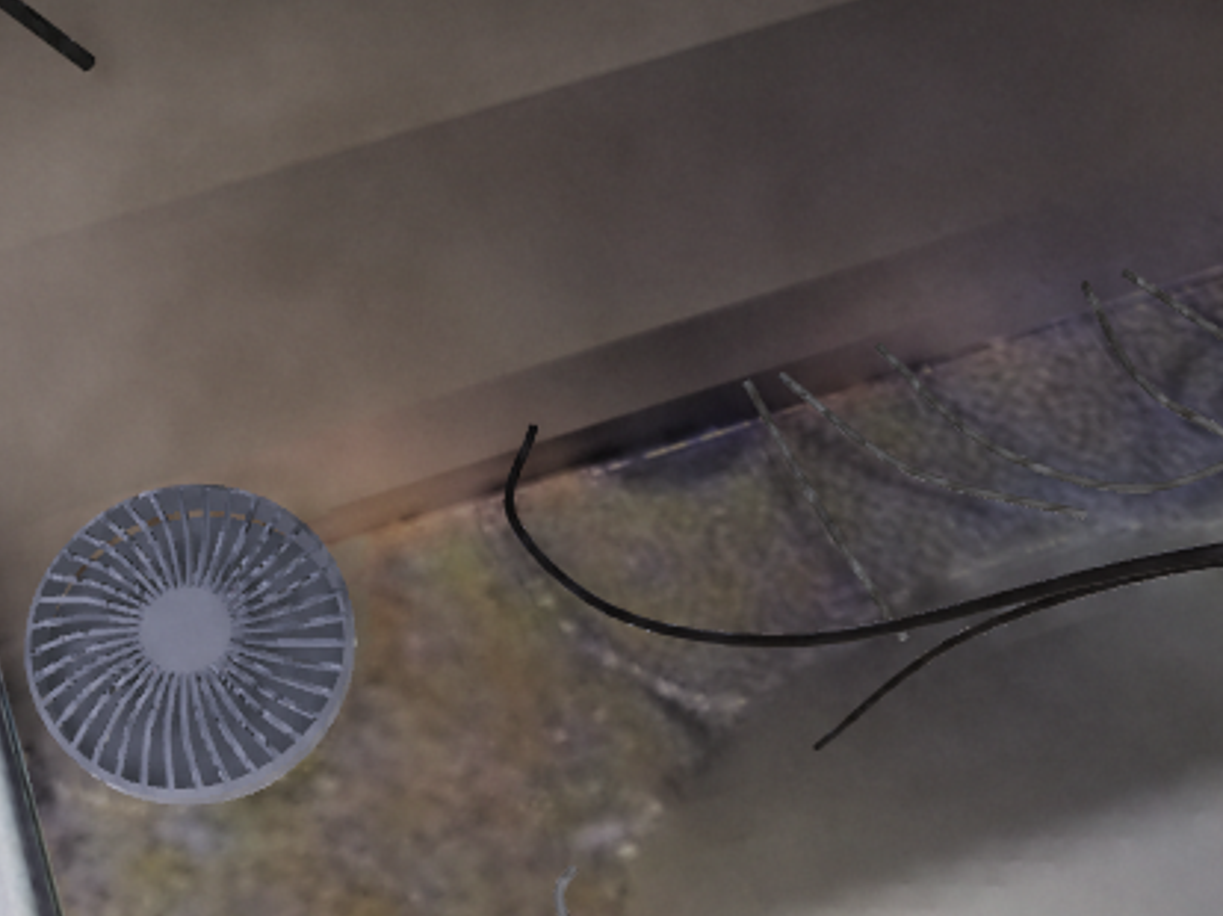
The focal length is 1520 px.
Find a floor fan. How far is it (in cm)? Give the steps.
Pixel: (231, 633)
Endpoints: (74, 761), (309, 526)
Size in the image = sqrt((309 - 74)^2 + (761 - 526)^2) = 332 px
Actual size: about 20.9 cm
Distance from the camera = focal length * actual size / size in the image = 1520 * 20.9 / 332 = 95.7 cm
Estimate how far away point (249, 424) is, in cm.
111.8
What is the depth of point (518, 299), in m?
1.16
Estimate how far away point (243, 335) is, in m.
1.16
